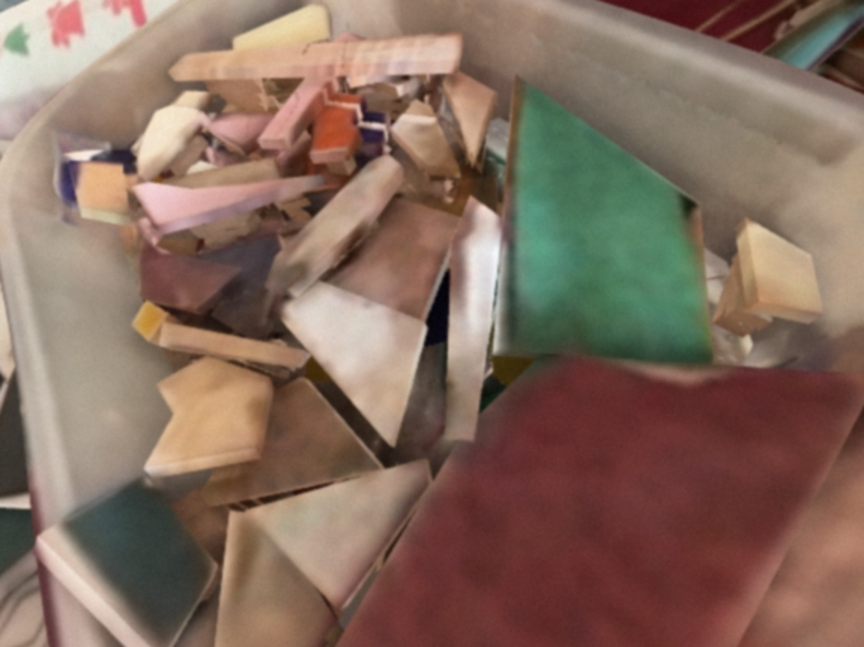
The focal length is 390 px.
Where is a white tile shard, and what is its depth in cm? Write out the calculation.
Location: (386, 347)
Edges: (332, 379), (406, 315)
Size in pixels = √((406 − 332)² + (379 − 315)²) = 98 px
Real size ≈ 2.8 cm
Distance from the camera = focal length × real size / size in pixels = 390 × 2.8 / 98 = 11.1 cm
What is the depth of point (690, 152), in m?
0.10
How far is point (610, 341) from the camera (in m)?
0.09
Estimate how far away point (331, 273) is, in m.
0.13
